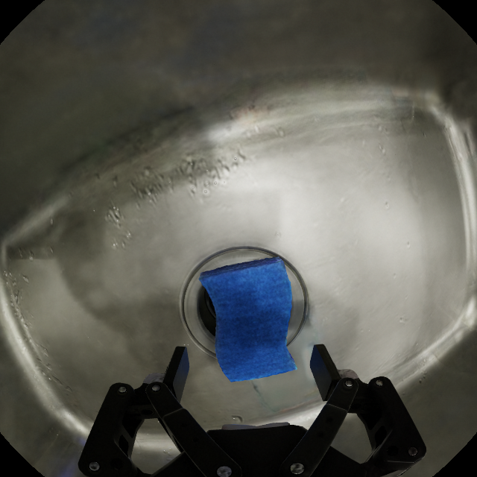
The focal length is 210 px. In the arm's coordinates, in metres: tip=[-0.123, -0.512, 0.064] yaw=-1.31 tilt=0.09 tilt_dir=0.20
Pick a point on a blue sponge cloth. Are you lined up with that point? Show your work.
Blue sponge cloth: pixel (260, 333)
Spot straight below the gripper: (248, 331)
Error right in the picture ≈ 0.011 m
Error up in the picture ≈ -0.002 m
Picture right, in the arm's axes = (cos(yaw), sin(yaw)) = (cos(-1.31), sin(-1.31)) = (0.258, -0.966)
Picture up, in the arm's axes = (-sin(yaw), cos(yaw)) = (0.966, 0.258)
Move = error right × picture right + error up × picture up = 0.011 × (0.258, -0.966) + (-0.002) × (0.966, 0.258) = (0.001, -0.011) m
New position = tip + move = (-0.123, -0.512) + (0.001, -0.011) = (-0.122, -0.523) m
Distance to move = √(0.001² + (-0.011)²) = 0.011 m
Lined up (within 0.02 m)? 0.011 < 0.02, so yes
